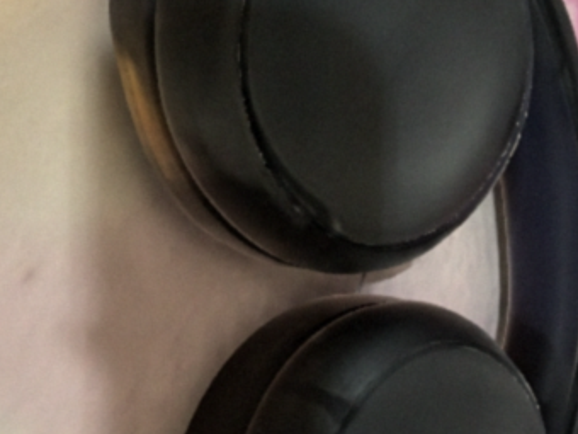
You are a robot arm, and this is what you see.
Estimate how far from the lens the black headphones seen at (x=454, y=45) is. Give it in centimetres.
Answer: 16.8 cm
Please report the distance between the lens and the surface at (x=199, y=387). Give it in centimetres.
Answer: 18.0 cm
Which one is more in the foreground, the surface at (x=274, y=84) or the surface at (x=470, y=416)?
Answer: the surface at (x=274, y=84)
What's the straight distance from the surface at (x=199, y=387) over to the black headphones seen at (x=454, y=45) (centimetres)?
Answer: 7.3 cm
What's the z-distance of the surface at (x=495, y=133) from the camera (centimetres)?
Answer: 17.5 cm
